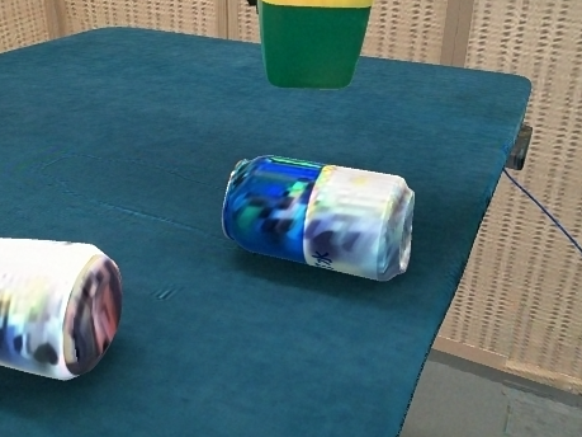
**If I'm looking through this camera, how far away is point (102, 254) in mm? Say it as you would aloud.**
Three hundred twenty-nine millimetres

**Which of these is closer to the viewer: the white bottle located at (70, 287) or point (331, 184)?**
The white bottle located at (70, 287)

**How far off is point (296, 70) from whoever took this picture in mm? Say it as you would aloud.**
Four hundred twenty-two millimetres

